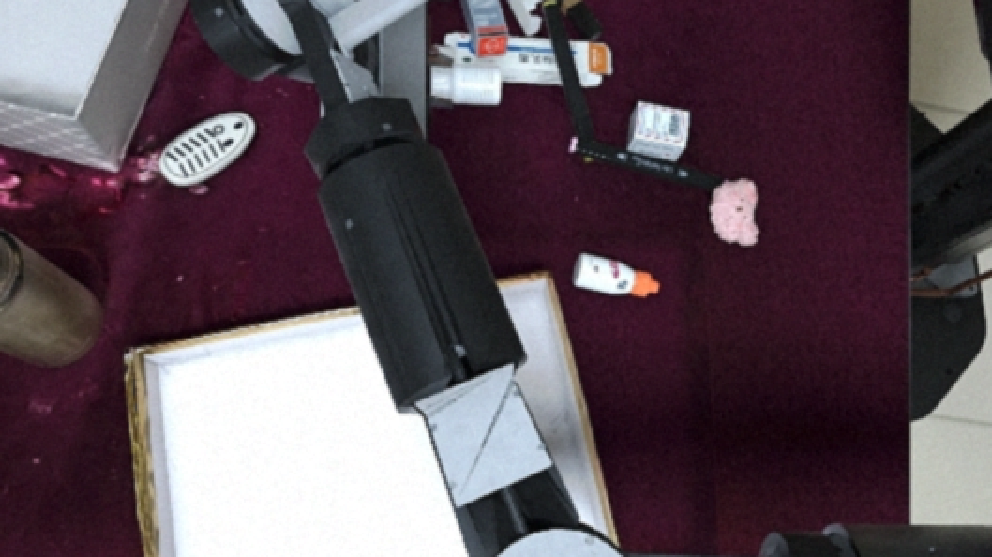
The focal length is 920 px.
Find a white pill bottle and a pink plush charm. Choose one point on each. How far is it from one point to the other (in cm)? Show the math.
White pill bottle: pixel (477, 89), depth ≈ 77.5 cm
Pink plush charm: pixel (737, 224), depth ≈ 80.3 cm
Offset across the image ≈ 25.0 cm
Depth offset = 80.3 − 77.5 = 2.8 cm
Total distance = √(offset across the image² + depth offset²) = √(25.0² + 2.8²) = 25.2 cm
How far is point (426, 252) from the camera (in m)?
0.404
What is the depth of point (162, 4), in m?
0.744
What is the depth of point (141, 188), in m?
0.738
